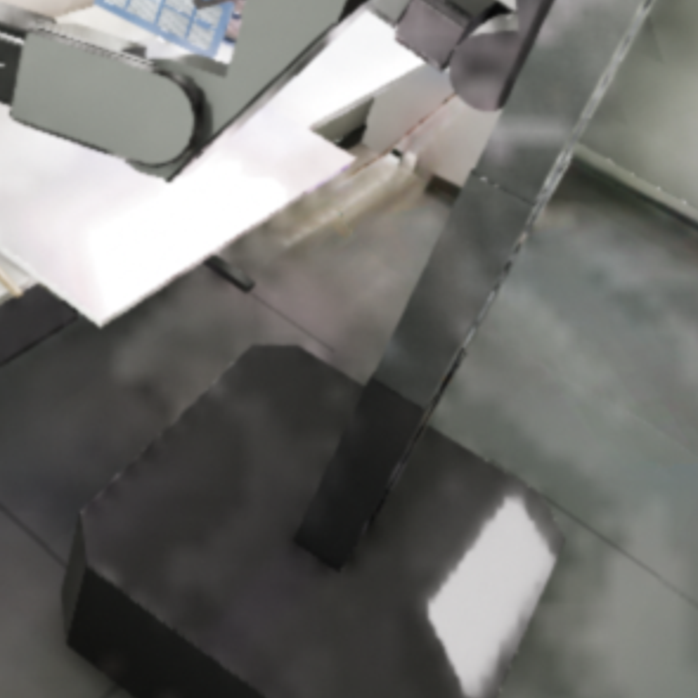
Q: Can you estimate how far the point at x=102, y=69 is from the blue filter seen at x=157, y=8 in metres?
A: Around 0.64 m
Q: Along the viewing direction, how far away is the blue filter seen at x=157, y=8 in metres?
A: Around 1.38 m
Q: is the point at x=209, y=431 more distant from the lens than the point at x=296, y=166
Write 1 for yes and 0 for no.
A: 1
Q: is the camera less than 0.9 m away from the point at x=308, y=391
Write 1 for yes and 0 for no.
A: 0
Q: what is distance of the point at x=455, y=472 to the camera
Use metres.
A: Around 1.70 m
